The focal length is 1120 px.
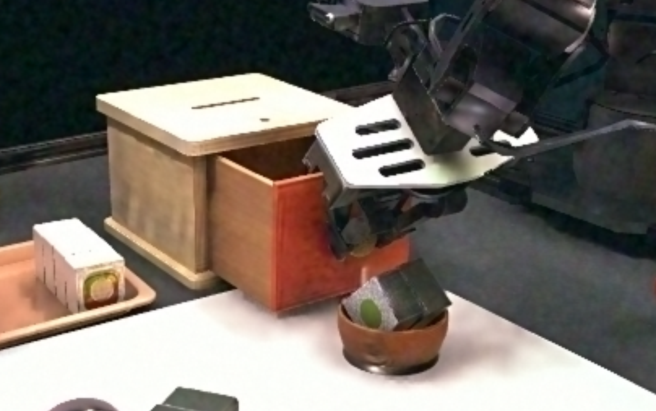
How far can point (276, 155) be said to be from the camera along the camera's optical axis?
0.845m

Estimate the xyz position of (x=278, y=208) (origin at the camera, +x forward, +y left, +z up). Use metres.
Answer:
(0.708, 0.031, -0.002)

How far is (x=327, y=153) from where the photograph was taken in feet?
2.049

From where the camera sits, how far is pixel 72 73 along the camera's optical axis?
1.069 metres

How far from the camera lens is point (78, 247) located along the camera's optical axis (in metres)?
0.747

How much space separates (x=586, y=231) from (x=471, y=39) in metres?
0.422

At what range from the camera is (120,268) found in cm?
73.6

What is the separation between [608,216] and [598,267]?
0.041 m

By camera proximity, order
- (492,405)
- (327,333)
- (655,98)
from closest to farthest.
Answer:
(492,405) < (327,333) < (655,98)

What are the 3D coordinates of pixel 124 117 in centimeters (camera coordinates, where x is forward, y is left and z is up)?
(82.0, 15.0, 6.4)

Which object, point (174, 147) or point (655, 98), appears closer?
point (174, 147)

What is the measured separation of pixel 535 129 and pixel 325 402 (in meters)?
0.637

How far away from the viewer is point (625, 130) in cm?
88.1

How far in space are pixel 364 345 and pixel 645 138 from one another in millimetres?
337

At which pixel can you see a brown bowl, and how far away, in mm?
(358, 353), 666 mm

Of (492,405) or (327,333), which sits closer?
(492,405)

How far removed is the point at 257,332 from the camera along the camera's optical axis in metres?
0.717

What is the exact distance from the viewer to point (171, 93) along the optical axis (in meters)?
0.870
